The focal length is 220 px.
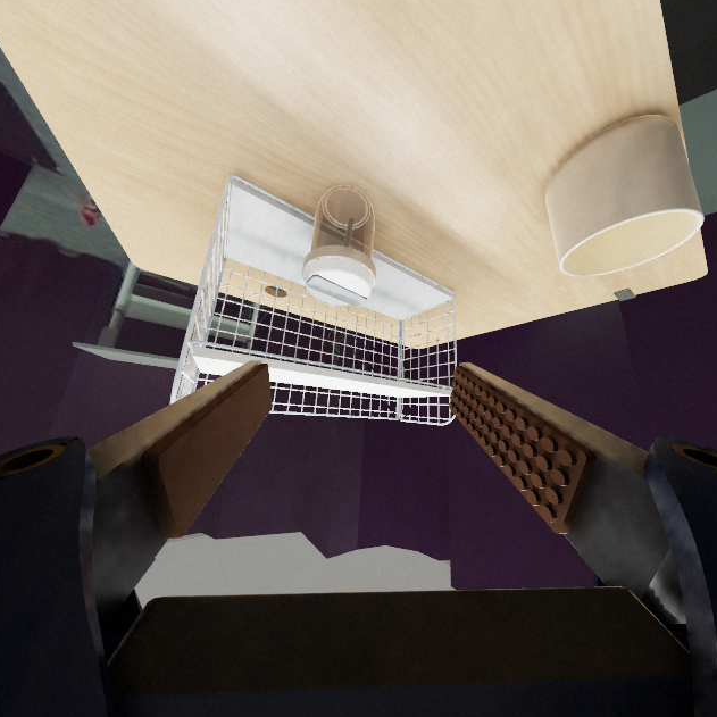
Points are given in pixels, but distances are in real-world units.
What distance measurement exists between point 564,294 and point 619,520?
21.24 inches

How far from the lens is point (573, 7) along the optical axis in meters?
0.132

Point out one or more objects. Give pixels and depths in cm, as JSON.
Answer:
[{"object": "translucent brown cup", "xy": [346, 227], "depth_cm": 22.4}, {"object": "cream mug", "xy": [609, 197], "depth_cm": 17.2}]

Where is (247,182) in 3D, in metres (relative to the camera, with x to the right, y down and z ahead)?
(-0.125, -0.197, 0.246)

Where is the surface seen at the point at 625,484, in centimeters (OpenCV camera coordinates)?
(4.4, 2.1, 3.7)

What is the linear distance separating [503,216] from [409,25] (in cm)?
19.7

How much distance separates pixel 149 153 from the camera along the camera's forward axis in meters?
0.226

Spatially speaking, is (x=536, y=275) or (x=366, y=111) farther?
(x=536, y=275)

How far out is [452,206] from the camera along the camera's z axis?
0.857 ft

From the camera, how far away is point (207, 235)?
33.4 centimetres

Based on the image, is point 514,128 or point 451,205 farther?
point 451,205

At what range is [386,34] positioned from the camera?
0.145m

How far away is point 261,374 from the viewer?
0.271ft

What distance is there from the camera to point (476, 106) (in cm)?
17.6

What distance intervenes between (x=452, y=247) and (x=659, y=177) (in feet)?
0.609

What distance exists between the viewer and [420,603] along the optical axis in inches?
0.79

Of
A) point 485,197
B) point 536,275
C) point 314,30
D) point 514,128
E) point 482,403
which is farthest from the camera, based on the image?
point 536,275

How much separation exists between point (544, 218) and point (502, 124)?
136mm
